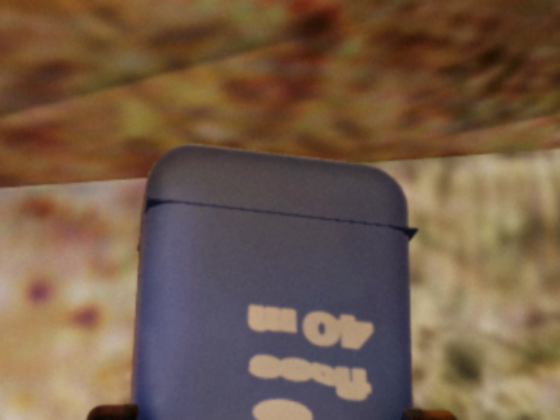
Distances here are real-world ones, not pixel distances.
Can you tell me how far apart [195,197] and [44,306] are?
0.265ft

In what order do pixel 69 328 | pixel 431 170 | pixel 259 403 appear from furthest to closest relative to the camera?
1. pixel 431 170
2. pixel 69 328
3. pixel 259 403

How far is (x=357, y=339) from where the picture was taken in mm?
125

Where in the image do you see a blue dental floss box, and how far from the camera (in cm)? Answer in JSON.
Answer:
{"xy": [300, 297], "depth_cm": 12.6}

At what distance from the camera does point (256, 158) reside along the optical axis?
0.445 ft

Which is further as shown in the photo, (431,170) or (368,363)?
(431,170)

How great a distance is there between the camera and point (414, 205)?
22.8 cm

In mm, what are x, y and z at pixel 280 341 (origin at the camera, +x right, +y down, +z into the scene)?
(0, 17, 123)

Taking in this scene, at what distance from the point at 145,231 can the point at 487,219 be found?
12.1 cm

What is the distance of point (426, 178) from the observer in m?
0.232

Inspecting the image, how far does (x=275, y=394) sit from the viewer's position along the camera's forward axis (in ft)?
0.392

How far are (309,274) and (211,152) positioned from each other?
0.074 ft

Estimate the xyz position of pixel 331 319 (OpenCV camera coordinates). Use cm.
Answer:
(0.7, 1.4, 12.6)

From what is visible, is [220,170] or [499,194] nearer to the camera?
[220,170]

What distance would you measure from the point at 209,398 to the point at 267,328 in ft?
0.040

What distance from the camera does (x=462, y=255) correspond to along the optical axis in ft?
0.734

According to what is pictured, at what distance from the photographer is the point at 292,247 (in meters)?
0.130

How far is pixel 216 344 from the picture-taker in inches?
4.75
